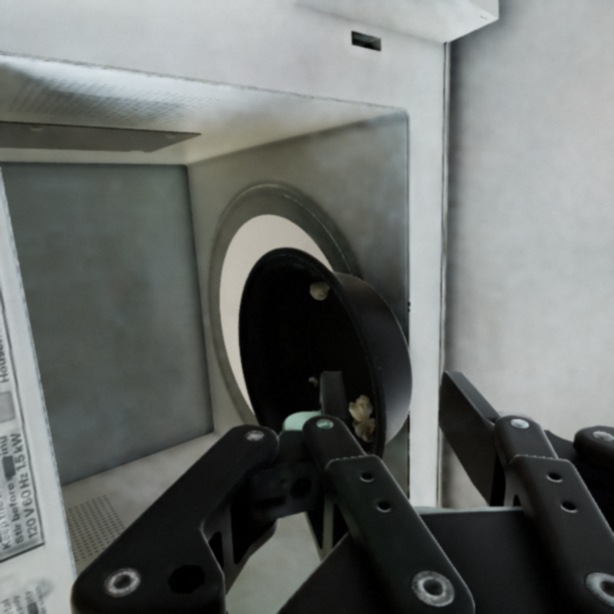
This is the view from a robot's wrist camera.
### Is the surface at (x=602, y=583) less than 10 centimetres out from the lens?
yes

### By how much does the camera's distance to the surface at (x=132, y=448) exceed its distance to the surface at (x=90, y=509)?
9.0 centimetres

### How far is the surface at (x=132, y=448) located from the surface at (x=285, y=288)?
32.6 centimetres

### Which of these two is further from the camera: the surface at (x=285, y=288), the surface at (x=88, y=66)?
the surface at (x=285, y=288)

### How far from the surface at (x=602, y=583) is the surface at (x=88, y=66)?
21.0 centimetres

